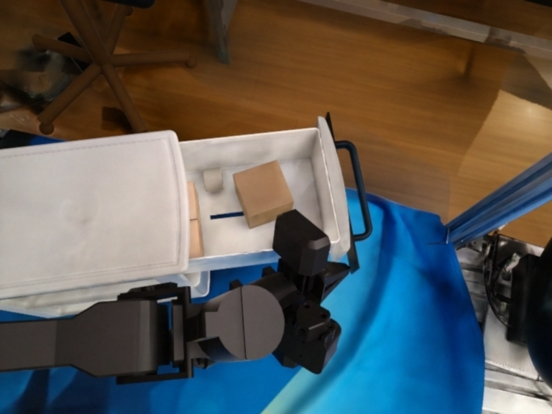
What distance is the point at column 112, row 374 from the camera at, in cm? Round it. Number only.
37

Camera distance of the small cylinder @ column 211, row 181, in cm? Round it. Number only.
59

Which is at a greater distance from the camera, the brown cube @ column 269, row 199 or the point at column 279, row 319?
brown cube @ column 269, row 199

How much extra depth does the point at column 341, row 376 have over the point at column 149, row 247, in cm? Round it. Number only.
14

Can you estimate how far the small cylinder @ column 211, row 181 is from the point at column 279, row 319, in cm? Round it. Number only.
27

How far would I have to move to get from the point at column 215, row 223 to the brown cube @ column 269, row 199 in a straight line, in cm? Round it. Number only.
9

